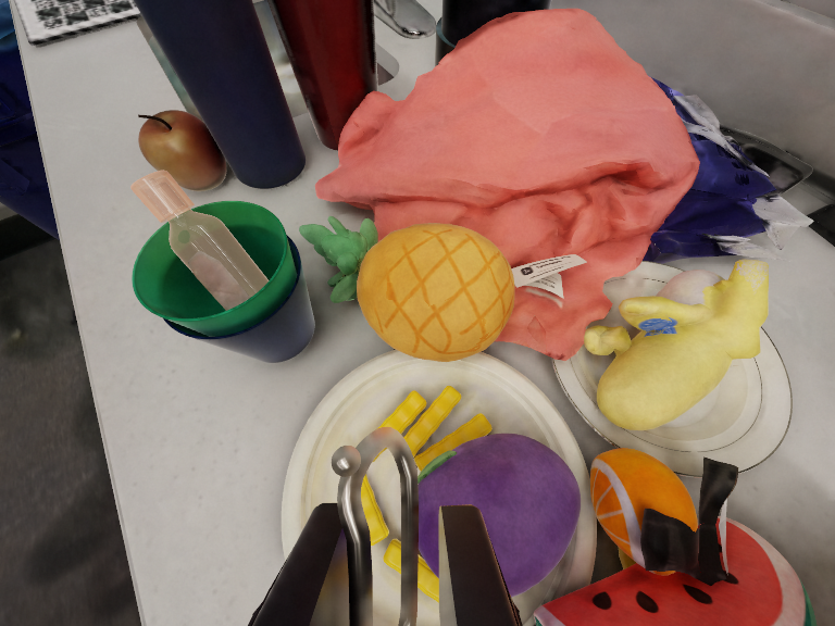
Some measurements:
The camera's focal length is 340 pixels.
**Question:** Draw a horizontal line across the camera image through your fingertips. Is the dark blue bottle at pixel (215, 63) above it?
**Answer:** yes

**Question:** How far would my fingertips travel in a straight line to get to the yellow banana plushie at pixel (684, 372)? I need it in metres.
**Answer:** 0.203

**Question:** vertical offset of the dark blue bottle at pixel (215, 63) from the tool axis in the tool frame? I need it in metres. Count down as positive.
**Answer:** -0.227

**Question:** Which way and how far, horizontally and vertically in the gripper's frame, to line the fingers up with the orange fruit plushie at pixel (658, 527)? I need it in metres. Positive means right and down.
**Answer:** (0.112, 0.049)

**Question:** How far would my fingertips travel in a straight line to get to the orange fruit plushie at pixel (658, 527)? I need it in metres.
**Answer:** 0.155

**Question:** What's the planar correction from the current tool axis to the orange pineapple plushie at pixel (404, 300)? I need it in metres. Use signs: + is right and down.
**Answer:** (-0.003, -0.056)

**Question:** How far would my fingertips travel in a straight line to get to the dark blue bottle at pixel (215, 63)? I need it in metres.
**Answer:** 0.314

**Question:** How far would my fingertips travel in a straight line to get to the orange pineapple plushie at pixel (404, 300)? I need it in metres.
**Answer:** 0.133

